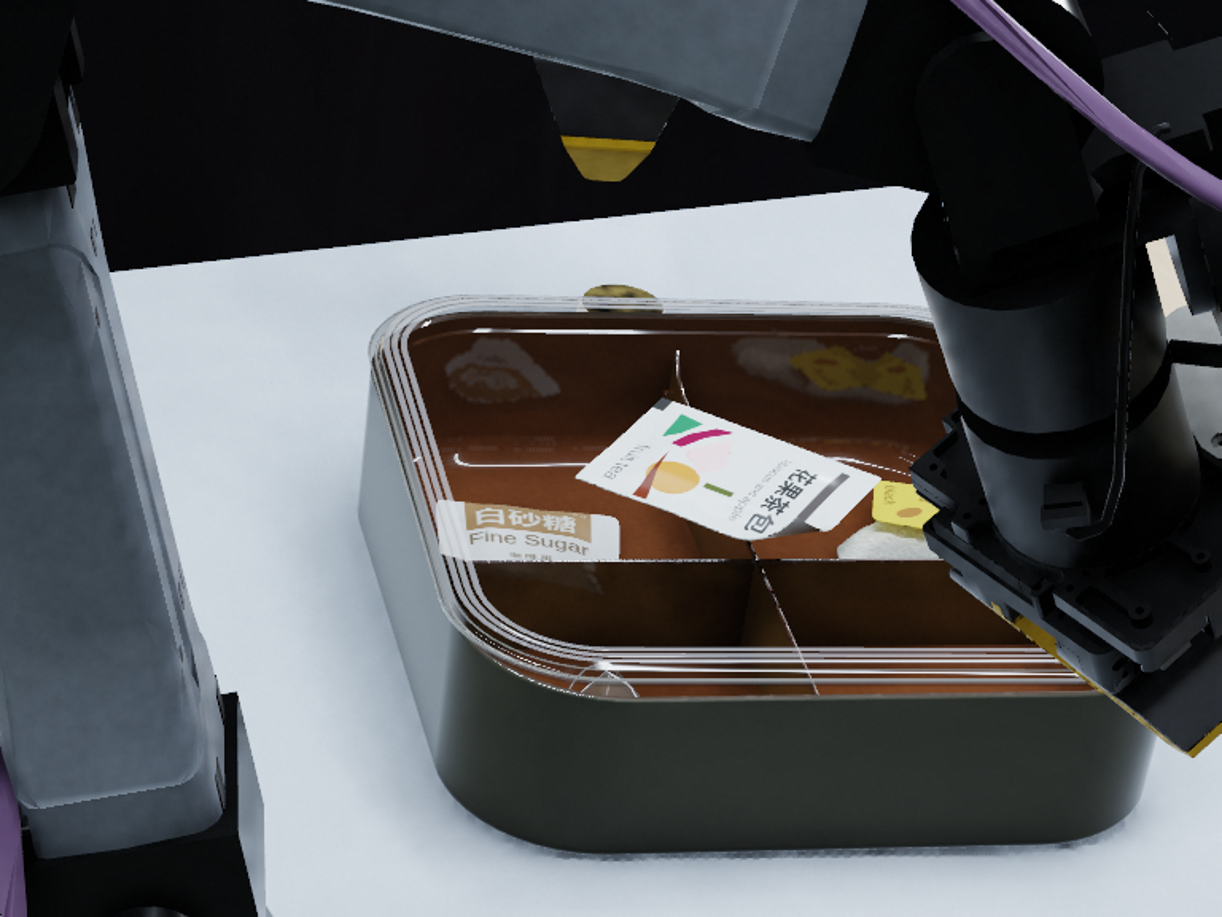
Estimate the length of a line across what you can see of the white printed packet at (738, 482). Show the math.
True span ≈ 8.6 cm
Endpoints: (619, 438), (841, 520)
Span in the image = √((841 - 619)² + (520 - 438)²) = 237 px
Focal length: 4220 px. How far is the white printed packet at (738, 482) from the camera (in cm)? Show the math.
Distance = focal length × true span / span in the image = 4220 × 8.6 / 237 = 153.1 cm
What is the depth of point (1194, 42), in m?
2.85
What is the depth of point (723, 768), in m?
1.38
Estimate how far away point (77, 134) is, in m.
1.04
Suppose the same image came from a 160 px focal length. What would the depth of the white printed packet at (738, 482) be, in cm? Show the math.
Distance = focal length × true span / span in the image = 160 × 8.6 / 237 = 5.8 cm
